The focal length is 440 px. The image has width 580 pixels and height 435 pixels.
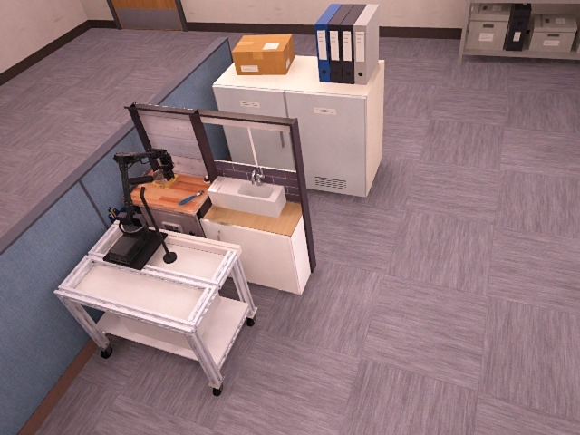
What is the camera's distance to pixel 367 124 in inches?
93.57

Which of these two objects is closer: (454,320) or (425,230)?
(454,320)

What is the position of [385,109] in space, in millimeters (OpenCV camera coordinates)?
(745, -844, 3464)

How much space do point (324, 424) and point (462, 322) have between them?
31.43 inches

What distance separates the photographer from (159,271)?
6.082ft

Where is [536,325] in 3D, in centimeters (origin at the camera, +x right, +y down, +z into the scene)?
(112.0, 49.3, 202.3)

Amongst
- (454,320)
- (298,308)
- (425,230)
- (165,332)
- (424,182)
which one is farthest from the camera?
(424,182)

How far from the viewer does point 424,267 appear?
233.2cm

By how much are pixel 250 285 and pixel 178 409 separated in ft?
2.324

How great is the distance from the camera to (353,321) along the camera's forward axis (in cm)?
215.7

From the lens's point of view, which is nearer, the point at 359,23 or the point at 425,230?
the point at 359,23

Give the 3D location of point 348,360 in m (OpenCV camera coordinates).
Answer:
(0.265, 0.648, 2.017)

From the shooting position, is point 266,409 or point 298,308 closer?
point 266,409

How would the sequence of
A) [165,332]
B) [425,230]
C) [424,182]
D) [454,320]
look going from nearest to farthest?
[165,332] → [454,320] → [425,230] → [424,182]

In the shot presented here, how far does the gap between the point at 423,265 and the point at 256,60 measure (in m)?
1.454

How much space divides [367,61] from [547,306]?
147.2 centimetres

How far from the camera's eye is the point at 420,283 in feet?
7.435

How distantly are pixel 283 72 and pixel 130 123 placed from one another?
2.921ft

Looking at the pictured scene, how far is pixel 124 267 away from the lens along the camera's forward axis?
6.188 feet

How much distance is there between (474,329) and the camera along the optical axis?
2.048 meters

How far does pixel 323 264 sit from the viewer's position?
243.4 cm

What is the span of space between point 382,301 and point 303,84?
1.223 m

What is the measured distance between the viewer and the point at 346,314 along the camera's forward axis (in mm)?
2187
